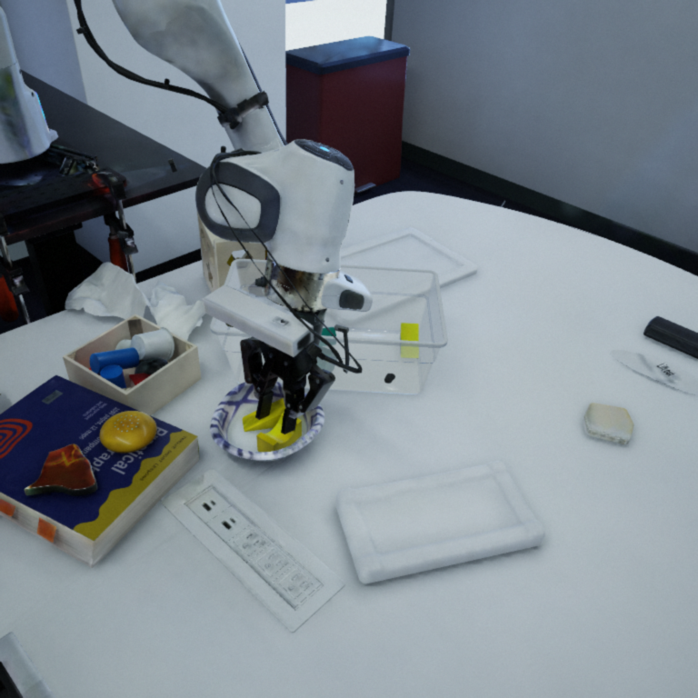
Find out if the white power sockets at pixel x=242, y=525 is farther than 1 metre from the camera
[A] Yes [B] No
B
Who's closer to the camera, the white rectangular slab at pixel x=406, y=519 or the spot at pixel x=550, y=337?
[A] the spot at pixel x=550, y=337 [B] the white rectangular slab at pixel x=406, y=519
B
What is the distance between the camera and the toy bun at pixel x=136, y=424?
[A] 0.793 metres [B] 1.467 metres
A
